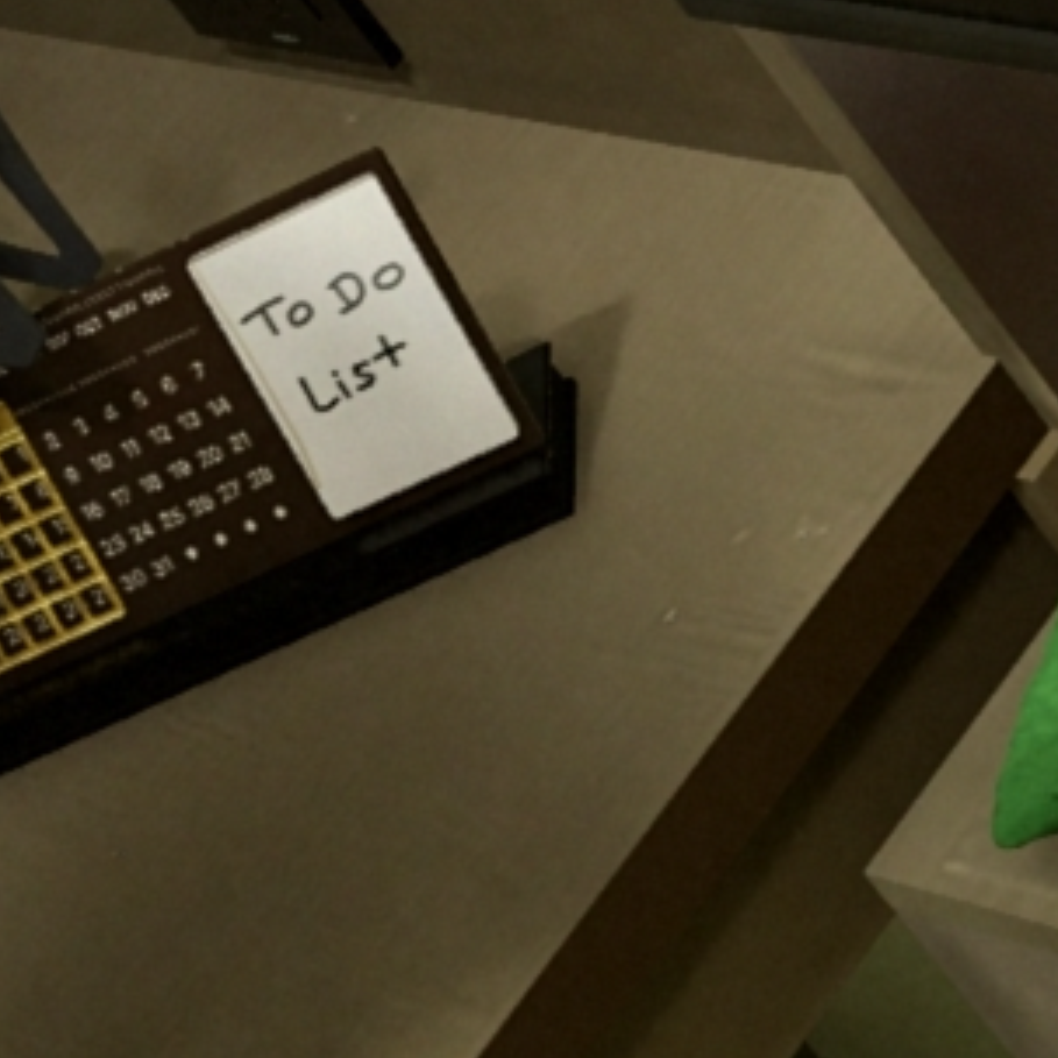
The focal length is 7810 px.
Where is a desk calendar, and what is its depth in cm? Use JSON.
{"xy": [312, 438], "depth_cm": 266.3}
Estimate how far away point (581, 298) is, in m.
2.74
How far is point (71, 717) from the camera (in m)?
2.71
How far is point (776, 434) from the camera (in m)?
2.62
